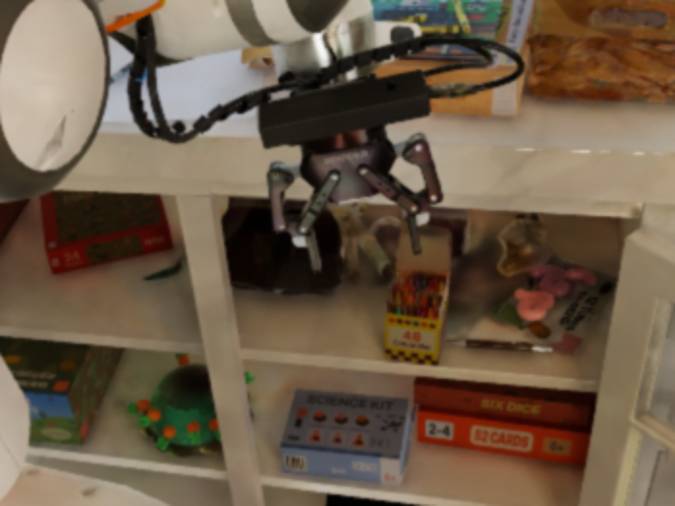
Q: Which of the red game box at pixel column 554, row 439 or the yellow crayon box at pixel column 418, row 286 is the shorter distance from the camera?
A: The yellow crayon box, by the look of it.
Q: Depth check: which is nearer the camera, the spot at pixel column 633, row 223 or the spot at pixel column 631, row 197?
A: The closer one is the spot at pixel column 631, row 197.
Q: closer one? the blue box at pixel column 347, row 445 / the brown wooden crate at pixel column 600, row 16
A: Should be the brown wooden crate.
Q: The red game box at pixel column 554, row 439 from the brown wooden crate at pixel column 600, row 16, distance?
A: It comes to 0.6 m.
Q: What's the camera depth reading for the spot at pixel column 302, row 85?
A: I'd estimate 0.8 m.
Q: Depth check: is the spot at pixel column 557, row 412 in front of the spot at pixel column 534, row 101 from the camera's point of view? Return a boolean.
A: false
